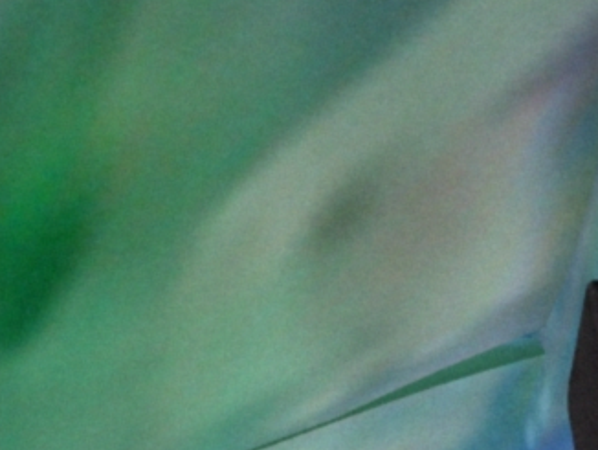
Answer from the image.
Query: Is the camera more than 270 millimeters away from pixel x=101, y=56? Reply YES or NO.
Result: NO
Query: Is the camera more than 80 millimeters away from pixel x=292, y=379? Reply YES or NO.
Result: YES
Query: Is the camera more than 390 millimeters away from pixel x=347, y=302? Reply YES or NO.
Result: NO
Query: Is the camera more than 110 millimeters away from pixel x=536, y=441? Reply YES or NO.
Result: YES
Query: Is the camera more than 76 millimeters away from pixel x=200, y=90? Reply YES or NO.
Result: YES
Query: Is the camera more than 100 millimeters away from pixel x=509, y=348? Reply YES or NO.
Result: YES
